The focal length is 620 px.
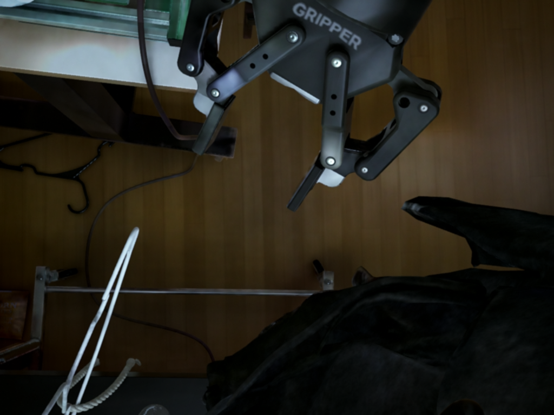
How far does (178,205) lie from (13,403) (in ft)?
2.18

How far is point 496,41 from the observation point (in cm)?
174.4

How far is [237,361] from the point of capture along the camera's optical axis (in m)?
1.05

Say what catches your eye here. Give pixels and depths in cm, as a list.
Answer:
- white hanger [66, 388]: 84.6 cm
- twisted rope [127, 368]: 119.9 cm
- clothes rack [39, 330]: 149.8 cm

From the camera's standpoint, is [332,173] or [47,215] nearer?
[332,173]

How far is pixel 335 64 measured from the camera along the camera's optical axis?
1.022 feet

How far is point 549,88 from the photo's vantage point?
1.74m

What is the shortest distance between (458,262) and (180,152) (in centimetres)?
80.9

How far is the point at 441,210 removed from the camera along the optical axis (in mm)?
689

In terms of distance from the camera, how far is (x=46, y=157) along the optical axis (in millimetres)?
1659

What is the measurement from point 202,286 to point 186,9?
0.87 meters

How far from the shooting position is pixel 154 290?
60.25 inches

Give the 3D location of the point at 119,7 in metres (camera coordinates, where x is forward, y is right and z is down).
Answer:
(0.935, -0.236, -0.301)

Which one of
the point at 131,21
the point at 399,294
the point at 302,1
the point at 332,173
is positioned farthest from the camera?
the point at 131,21

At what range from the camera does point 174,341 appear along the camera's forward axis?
5.373 feet

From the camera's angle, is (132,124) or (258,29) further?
(132,124)

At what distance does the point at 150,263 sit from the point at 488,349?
51.88 inches

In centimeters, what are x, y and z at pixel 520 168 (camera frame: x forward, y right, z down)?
(171.8, 67.0, -10.7)
